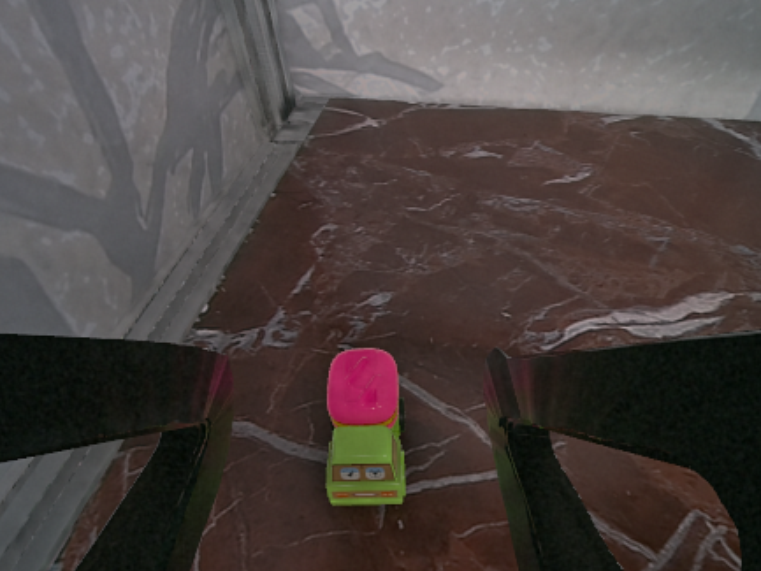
The fingertips lie closer to one of the spot at pixel (x=628, y=239) and the green toy car: the green toy car.
Aligning the fingers with the spot at pixel (x=689, y=508), as seen in the wrist camera, takes a vertical move of 2.7 inches down.
The sideways correction needed to align the end effector with the spot at pixel (x=689, y=508) is 4.4 inches to the right.
Only counting the approach direction, the spot at pixel (x=689, y=508) is forward of the fingertip plane by 2.4 inches.
